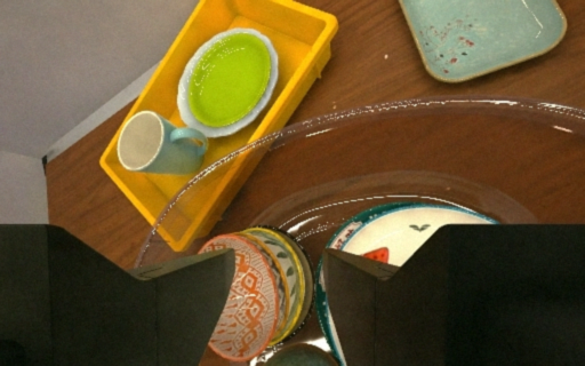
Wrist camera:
Between pixel (x=33, y=111) and pixel (x=400, y=255), the one that lies farther from the camera is pixel (x=33, y=111).
The camera is separated from the bowl located at (x=278, y=253) by 24.7 centimeters.
In the real scene, the bowl located at (x=278, y=253) and the light blue mug located at (x=142, y=145) are separated by 28.3 centimeters, point to point.
The camera sees pixel (x=191, y=28) at a depth of 41.0 centimeters.
The straight-line distance between the white plate located at (x=181, y=103) and the green plate located at (x=229, y=100) is 8.6 centimeters.
The segment joining pixel (x=557, y=18) and pixel (x=400, y=255) has a length of 30.1 centimeters.
The distance from the camera to pixel (x=479, y=33) is 30.0 centimeters.
